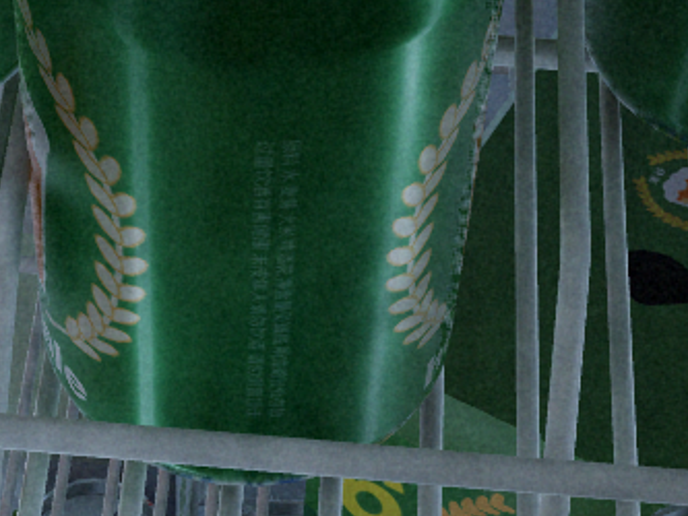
Operator: At what distance from the camera does the wire shelf near (x=527, y=374) appear, in centimeters? Leave out the unit.
Robot: 35.1
Operator: Distance from the wire shelf near (x=527, y=374) to the surface at (x=224, y=308), in centimeters? Leave out the unit.
Robot: 7.7
Operator: Range to the surface at (x=269, y=221), in centimeters? Leave out the unit.
Robot: 27.6
Operator: How far into the scene is the surface at (x=447, y=217), counting from the camera, in centimeters? Leave out the unit.
Robot: 29.8
Operator: Tell me which of the surface at (x=224, y=308) and the surface at (x=552, y=79) is more distant from the lens.
Robot: surface at (x=552, y=79)
Operator: How far into the scene is the surface at (x=282, y=83), counting from the camera, in centimeters? Leave out the unit.
Robot: 25.6
Operator: Let me know the depth of the surface at (x=143, y=362). Use centimeters. Leave out the unit.
Robot: 30.5
Operator: How far is the surface at (x=674, y=232) from where the picture was taken, in centimeters? Leave out the unit.
Robot: 57.2
